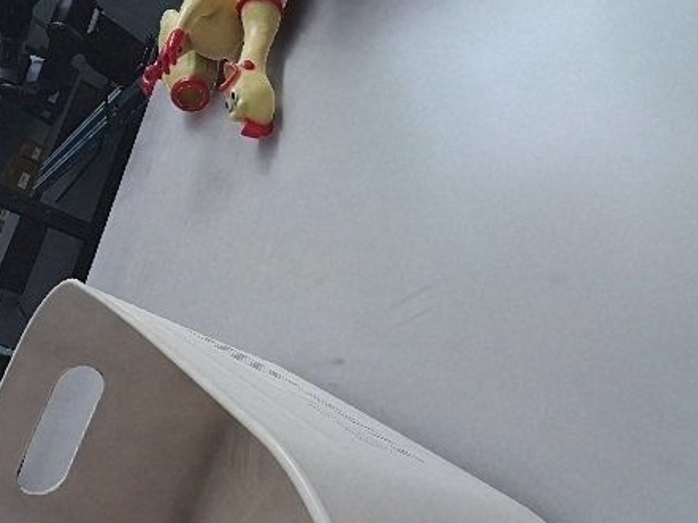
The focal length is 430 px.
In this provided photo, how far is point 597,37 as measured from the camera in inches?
9.46

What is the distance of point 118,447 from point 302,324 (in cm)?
13.9

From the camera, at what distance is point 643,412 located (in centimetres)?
17.1

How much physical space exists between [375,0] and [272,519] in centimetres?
39.0

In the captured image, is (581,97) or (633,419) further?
(581,97)

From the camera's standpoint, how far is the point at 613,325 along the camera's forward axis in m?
0.19

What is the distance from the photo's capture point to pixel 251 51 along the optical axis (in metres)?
0.40

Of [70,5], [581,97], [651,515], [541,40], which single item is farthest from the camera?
[70,5]

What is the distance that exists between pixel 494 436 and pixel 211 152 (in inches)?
15.82

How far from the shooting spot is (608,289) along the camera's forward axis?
7.59 inches

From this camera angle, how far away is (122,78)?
752mm

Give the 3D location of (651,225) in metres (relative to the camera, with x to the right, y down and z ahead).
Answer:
(0.109, -0.012, 0.194)

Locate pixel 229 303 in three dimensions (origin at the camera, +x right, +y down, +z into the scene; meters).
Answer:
(-0.104, 0.036, 0.340)

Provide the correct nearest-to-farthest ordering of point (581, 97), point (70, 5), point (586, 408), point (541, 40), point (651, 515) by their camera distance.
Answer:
point (651, 515) < point (586, 408) < point (581, 97) < point (541, 40) < point (70, 5)

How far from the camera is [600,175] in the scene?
0.697 feet

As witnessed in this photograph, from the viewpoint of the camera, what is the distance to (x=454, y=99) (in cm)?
27.9

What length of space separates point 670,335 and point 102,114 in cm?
108.7

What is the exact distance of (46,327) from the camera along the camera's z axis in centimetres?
19.4

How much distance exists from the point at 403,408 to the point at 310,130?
238 mm

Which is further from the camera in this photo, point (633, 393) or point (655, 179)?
point (655, 179)

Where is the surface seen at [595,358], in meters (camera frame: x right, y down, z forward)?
(0.088, 0.038, 0.185)

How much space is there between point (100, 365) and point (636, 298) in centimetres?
25.3

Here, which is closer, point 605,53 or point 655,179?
point 655,179
